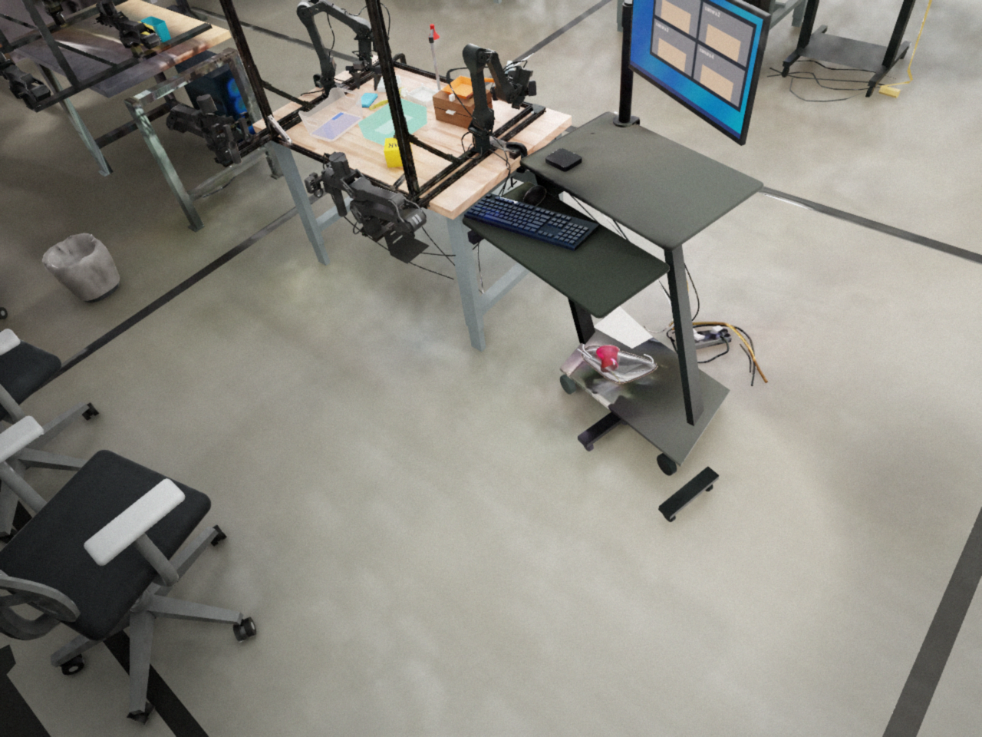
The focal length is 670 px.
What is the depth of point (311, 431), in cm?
291.8
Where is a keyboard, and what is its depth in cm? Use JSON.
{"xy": [554, 229], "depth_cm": 222.6}
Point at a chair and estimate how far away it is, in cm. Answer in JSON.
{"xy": [200, 497], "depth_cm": 209.3}
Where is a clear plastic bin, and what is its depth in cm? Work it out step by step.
Location: (339, 102)
Edges: (308, 132), (360, 95)
Size in the image = √((360 − 308)² + (132 − 95)²) = 64 px
Real size ≈ 27.8 cm
Distance from the camera = focal length × real size / size in the image = 670 × 27.8 / 64 = 291.0 cm
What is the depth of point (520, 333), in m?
3.171
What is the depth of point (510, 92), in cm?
257.4
